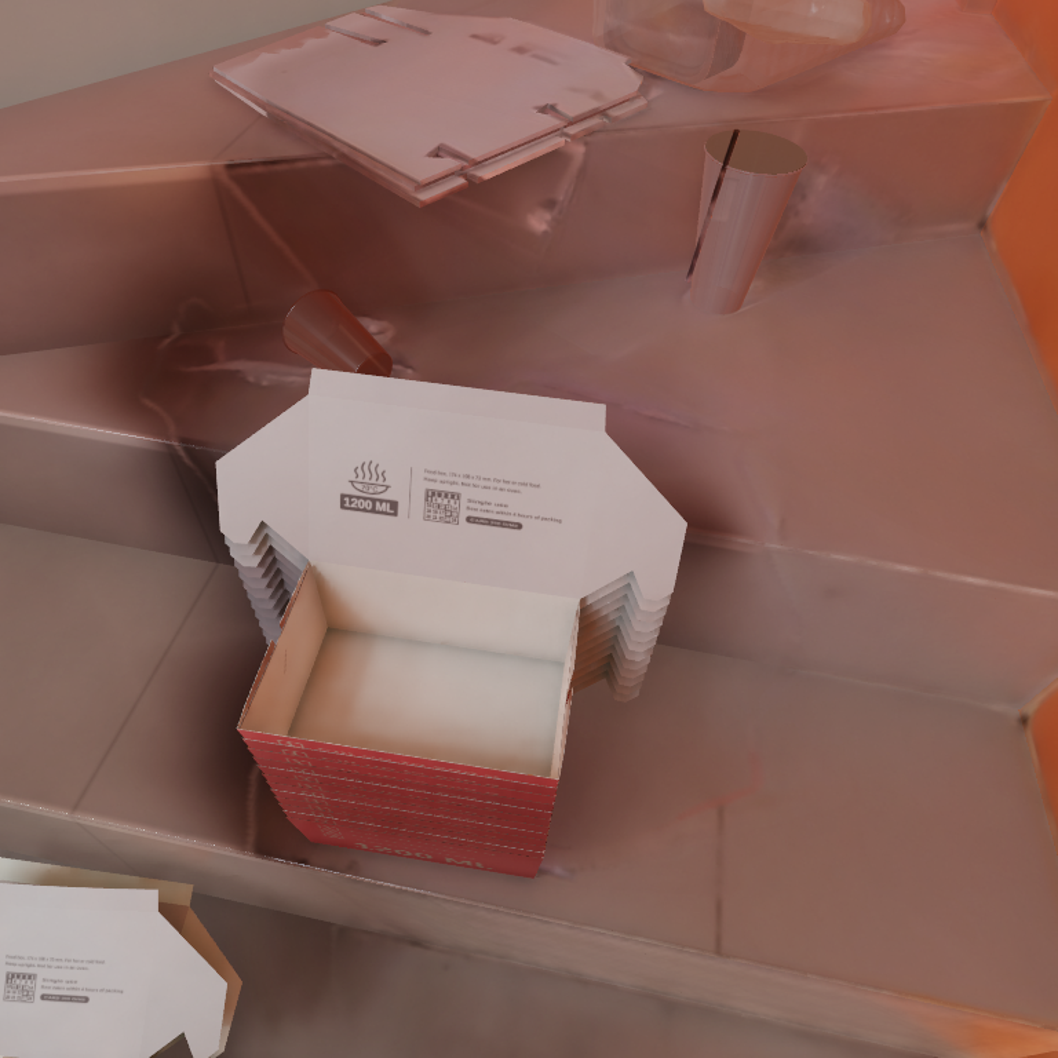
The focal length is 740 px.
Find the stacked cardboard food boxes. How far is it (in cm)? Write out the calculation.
Location: (342, 773)
Edges: (255, 760), (552, 808)
Apparent span = √((552 − 255)² + (808 − 760)²) = 301 px
Real span ≈ 17.6 cm
Distance = focal length × real span / apparent span = 740 × 17.6 / 301 = 43.3 cm
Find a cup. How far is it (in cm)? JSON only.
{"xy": [741, 201], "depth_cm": 66.0}
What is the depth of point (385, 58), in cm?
72.9
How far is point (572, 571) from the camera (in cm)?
46.3
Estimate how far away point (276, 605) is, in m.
0.54
